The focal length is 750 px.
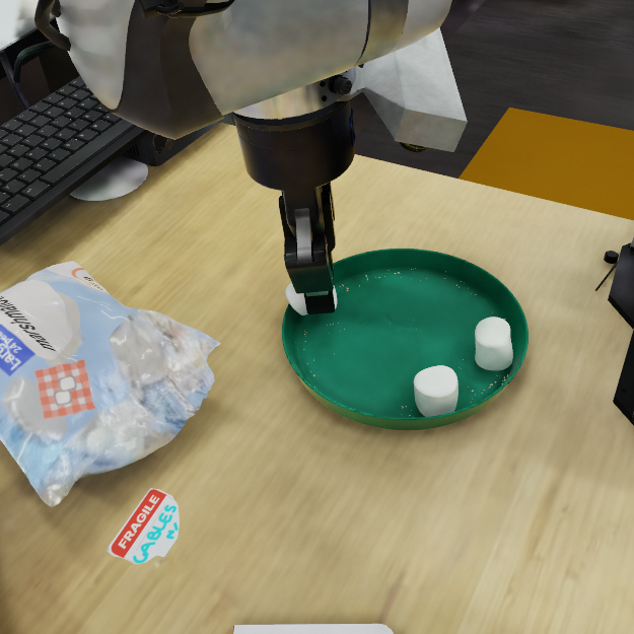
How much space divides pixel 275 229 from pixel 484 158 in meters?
1.567

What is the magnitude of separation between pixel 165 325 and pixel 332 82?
198 mm

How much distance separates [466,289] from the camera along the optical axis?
0.621m

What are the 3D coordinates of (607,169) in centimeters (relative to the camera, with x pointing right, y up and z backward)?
(79.4, 40.3, -205.9)

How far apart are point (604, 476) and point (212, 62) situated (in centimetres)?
36.5

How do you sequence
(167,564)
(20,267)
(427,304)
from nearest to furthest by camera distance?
(167,564) → (427,304) → (20,267)

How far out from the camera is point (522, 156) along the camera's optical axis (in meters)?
2.133

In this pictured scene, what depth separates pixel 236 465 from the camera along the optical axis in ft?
1.683

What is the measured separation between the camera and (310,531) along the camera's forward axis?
473mm

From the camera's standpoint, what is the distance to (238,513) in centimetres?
48.5

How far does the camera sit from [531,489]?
48.5cm

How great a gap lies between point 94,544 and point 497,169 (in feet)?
5.990

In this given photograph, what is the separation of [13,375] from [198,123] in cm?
24.2

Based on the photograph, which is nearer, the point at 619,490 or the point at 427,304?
the point at 619,490

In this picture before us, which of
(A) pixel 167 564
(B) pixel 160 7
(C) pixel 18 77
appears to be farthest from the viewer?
(C) pixel 18 77

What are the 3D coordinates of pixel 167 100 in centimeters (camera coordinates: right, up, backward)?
(-5.7, 8.3, -28.8)

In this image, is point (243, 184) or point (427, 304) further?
point (243, 184)

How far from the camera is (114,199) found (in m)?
0.757

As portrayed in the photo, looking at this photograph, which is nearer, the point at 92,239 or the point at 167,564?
the point at 167,564

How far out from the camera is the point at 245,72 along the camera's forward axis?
0.299m

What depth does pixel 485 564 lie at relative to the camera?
45.0 cm

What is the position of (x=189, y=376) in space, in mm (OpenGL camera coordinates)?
(-87, -41, -508)

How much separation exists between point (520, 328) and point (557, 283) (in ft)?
0.273
